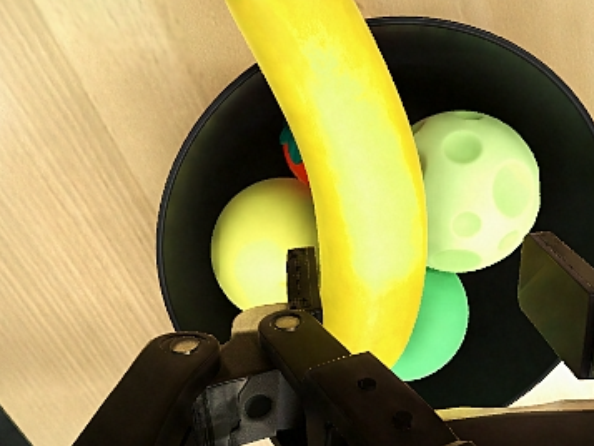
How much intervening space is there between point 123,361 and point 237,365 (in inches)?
8.38

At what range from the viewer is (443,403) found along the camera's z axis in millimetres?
258

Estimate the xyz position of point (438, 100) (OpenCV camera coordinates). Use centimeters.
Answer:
(6.0, -5.2, 25.6)

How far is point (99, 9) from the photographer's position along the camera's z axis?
0.248m

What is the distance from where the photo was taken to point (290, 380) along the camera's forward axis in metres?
0.099

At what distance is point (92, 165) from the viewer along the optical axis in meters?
0.269

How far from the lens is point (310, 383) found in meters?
0.090

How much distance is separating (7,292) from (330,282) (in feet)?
0.556

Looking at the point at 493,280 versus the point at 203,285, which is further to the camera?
the point at 493,280

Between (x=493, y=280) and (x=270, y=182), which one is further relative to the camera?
(x=493, y=280)

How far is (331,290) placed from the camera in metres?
0.206

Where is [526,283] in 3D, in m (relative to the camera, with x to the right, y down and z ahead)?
(0.060, 0.016, 0.155)

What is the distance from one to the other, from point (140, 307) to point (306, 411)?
21.4 cm

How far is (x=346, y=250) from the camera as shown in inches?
7.46

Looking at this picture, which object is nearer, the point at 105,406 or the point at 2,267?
the point at 105,406

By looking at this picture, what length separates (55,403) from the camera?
30.9 centimetres

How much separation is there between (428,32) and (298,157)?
6.3 cm

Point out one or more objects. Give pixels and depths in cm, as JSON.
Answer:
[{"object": "yellow toy banana", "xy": [350, 160], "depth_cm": 17.3}]
